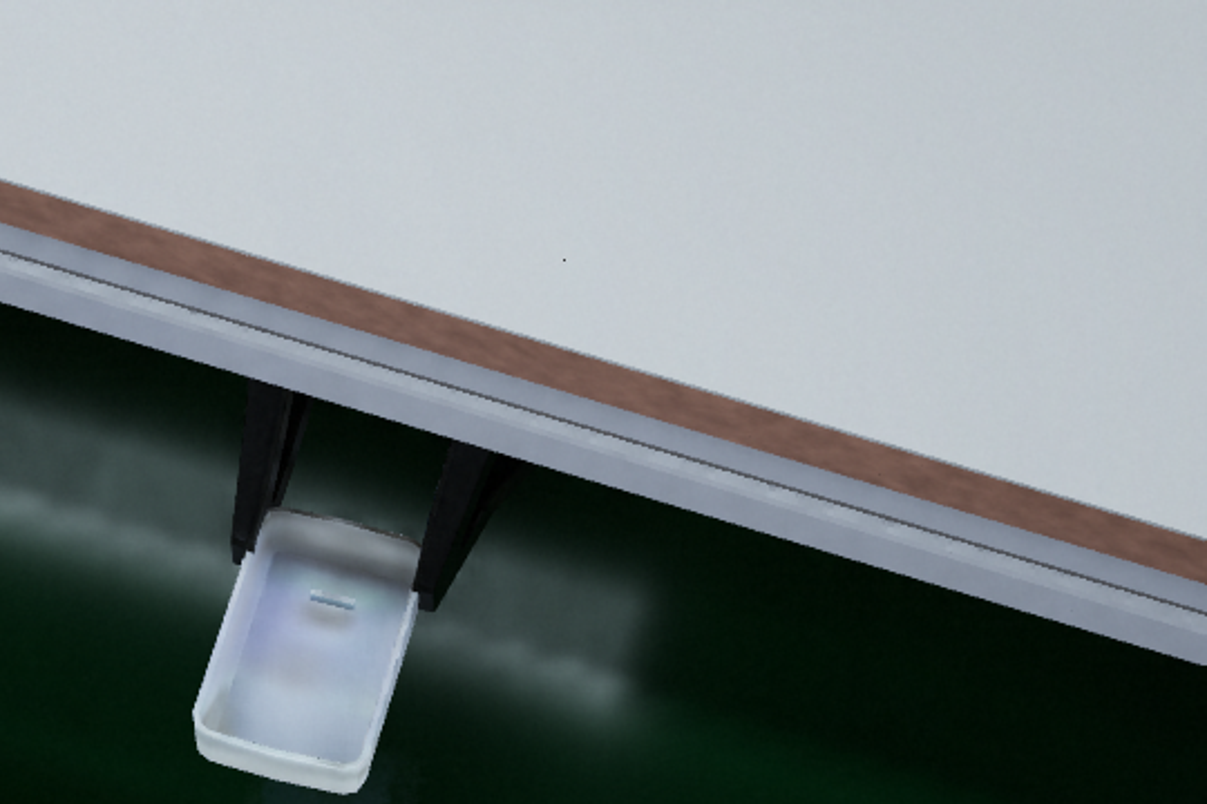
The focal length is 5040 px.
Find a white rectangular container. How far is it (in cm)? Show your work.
Position in the image: (316, 671)
Edge pixels: (269, 777), (348, 520)
Size in the image = √((348 − 269)² + (777 − 520)²) = 269 px
Physical size ≈ 6.1 cm
Depth = focal length × physical size / size in the image = 5040 × 6.1 / 269 = 114.3 cm
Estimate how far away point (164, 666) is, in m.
1.164
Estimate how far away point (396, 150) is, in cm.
74.8
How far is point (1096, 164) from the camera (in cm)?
74.7
